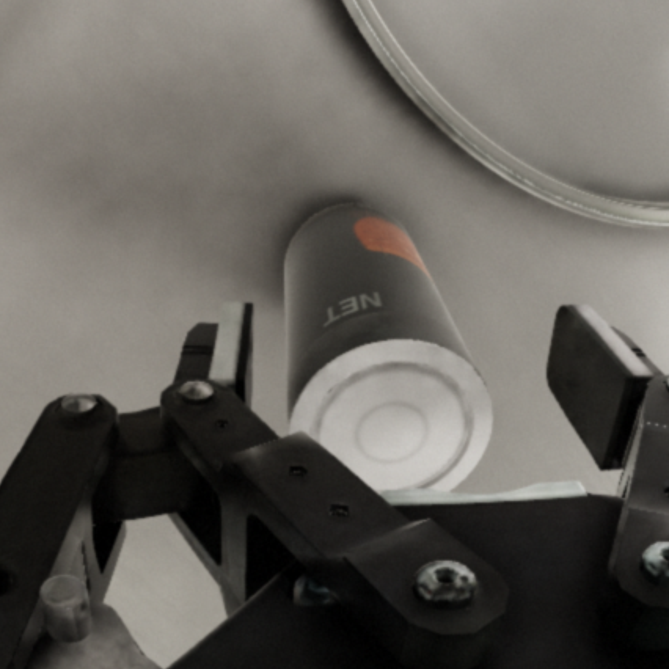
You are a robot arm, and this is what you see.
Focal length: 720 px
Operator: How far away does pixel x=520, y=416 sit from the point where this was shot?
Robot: About 25.4 centimeters.
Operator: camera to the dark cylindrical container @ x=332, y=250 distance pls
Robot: 18.0 centimeters from the camera.
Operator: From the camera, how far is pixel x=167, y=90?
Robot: About 19.4 centimeters.
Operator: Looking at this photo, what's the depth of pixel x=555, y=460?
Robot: It's about 26.4 centimeters away.
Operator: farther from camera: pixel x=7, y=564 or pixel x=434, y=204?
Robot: Pixel x=434, y=204 sits farther back.
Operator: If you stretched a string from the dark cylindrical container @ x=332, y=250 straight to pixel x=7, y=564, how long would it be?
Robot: About 12.1 centimeters.
